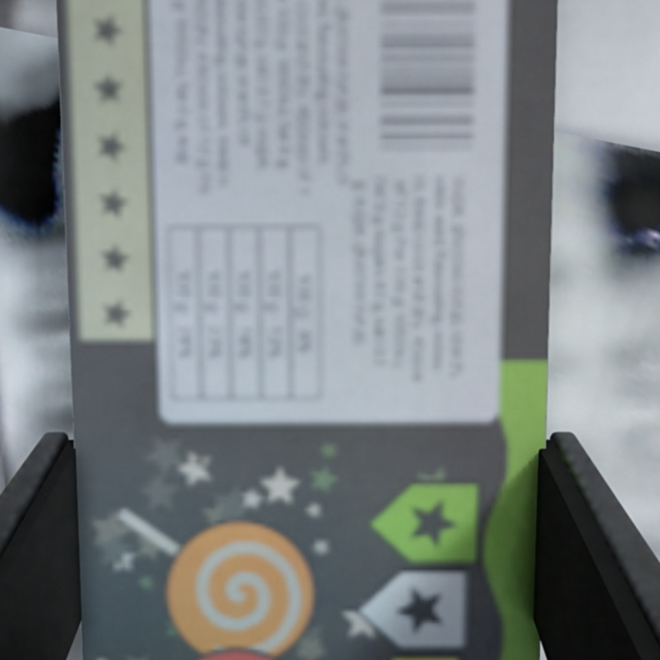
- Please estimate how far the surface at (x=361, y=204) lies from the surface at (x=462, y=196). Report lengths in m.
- ~0.016 meters
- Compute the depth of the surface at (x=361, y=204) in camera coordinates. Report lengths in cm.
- Maybe 10.9 centimeters.
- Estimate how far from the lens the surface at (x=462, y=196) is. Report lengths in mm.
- Estimated at 109 millimeters.
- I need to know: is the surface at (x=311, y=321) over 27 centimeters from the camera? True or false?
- false
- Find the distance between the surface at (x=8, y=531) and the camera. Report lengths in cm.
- Approximately 9.3 centimeters.
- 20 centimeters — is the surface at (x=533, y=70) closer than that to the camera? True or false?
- true
